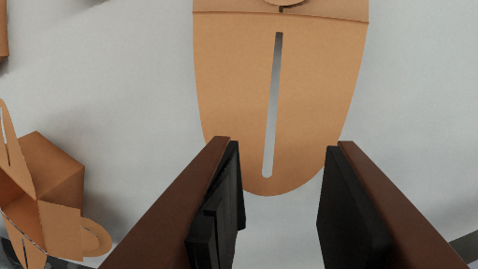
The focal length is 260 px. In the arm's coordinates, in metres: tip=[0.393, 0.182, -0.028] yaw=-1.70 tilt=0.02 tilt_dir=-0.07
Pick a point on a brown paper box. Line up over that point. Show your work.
Brown paper box: pixel (29, 160)
Where the gripper would land: (280, 142)
Error right in the picture ≈ -0.268 m
Error up in the picture ≈ -0.072 m
Picture right, in the arm's axes = (cos(yaw), sin(yaw)) = (cos(-1.70), sin(-1.70)) = (-0.129, -0.992)
Picture up, in the arm's axes = (-sin(yaw), cos(yaw)) = (0.992, -0.129)
Move = error right · picture right + error up · picture up = -0.268 · (-0.129, -0.992) + (-0.072) · (0.992, -0.129) = (-0.037, 0.275) m
New position = tip + move = (0.393, 0.182) + (-0.037, 0.275) = (0.356, 0.457) m
Distance to move = √((-0.037)² + 0.275²) = 0.277 m
Lined up before the move (within 0.02 m)? 0.277 ≥ 0.02, so no
